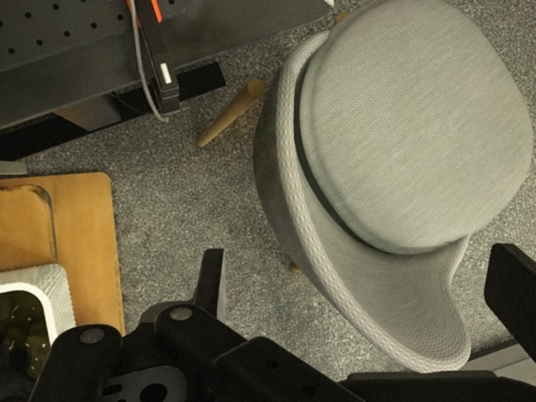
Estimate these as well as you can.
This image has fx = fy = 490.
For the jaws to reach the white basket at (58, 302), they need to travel 225 millimetres to the left, 183 millimetres down and 272 millimetres forward.
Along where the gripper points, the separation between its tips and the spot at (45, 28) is 327 millimetres.
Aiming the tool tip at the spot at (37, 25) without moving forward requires 227 millimetres to the left and 73 millimetres up.
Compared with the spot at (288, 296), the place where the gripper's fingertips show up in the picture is higher.
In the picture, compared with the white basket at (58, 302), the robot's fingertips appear higher.
